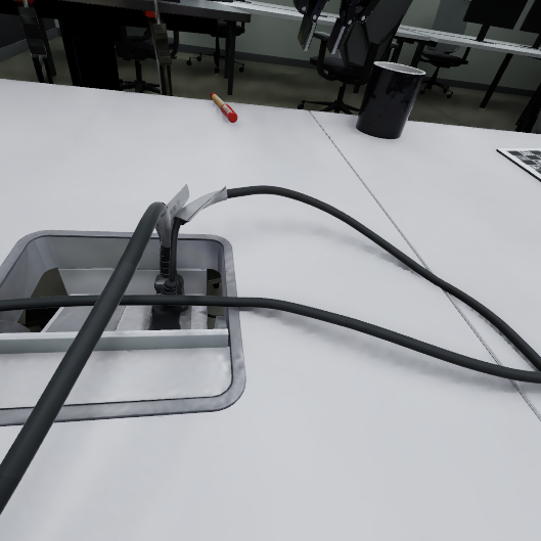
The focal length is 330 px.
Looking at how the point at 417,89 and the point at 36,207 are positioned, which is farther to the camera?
the point at 417,89

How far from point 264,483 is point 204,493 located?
0.089ft

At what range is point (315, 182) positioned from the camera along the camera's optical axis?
39.7 cm

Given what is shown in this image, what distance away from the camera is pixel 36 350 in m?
0.17

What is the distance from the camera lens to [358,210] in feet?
1.18

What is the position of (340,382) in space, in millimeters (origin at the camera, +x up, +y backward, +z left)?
(-67, -193, -41)

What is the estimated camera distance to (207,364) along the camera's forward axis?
187mm

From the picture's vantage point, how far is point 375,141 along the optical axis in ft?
1.80

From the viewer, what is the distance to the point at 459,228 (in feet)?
1.18

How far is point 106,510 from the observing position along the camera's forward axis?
0.430ft

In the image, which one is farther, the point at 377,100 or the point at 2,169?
the point at 377,100

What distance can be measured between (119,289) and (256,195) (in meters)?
0.25

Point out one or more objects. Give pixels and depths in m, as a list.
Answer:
- black cable (517, 343): 0.233 m
- mug (402, 83): 0.509 m

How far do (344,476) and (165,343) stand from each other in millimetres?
117

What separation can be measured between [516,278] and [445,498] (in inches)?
9.00

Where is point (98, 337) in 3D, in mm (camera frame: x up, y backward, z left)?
(-23, -109, 58)

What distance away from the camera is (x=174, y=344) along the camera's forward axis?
0.19 metres
